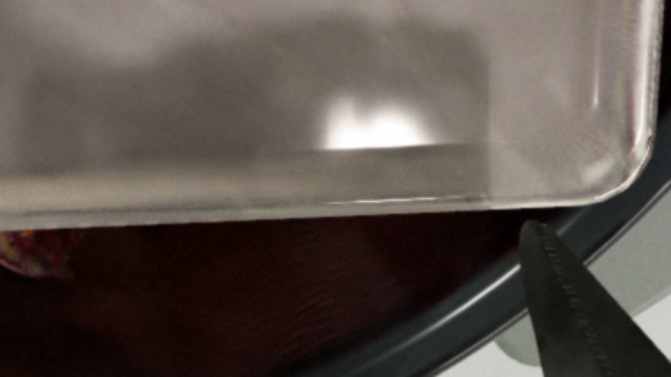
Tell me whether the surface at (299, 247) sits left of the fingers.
nope
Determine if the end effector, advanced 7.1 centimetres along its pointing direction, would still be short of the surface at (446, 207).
nope
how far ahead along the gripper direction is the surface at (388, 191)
~3.4 centimetres
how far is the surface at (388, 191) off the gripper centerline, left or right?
3.5 centimetres to the right
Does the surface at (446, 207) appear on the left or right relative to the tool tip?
right
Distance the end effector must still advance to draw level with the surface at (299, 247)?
~7.3 centimetres
